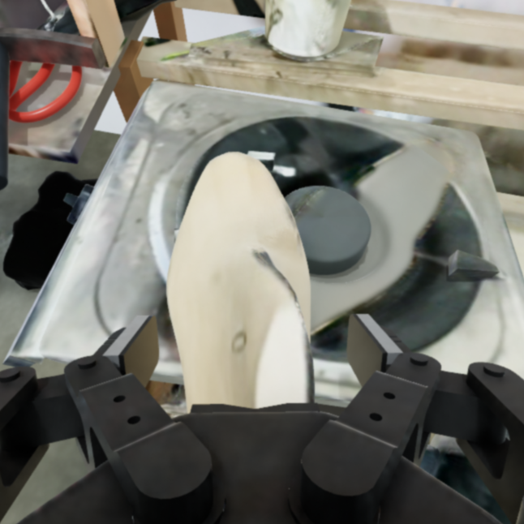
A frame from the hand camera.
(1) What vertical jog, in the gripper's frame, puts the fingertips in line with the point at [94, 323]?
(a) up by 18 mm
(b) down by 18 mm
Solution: b
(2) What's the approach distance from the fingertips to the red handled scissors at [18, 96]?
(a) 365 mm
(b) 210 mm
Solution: b
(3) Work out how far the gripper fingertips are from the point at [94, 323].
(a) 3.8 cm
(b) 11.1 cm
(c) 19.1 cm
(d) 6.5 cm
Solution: b
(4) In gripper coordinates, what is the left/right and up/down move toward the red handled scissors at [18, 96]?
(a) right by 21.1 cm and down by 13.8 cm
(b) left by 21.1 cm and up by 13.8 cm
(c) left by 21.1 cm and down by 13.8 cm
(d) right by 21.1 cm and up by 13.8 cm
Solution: b
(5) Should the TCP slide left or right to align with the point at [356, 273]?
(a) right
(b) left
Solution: a
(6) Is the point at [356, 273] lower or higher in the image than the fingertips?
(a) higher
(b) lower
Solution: a
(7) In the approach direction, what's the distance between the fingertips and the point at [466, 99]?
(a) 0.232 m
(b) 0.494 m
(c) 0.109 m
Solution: a
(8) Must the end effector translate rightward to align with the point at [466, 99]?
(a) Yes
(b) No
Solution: a
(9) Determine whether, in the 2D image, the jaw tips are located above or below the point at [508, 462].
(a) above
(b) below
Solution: a
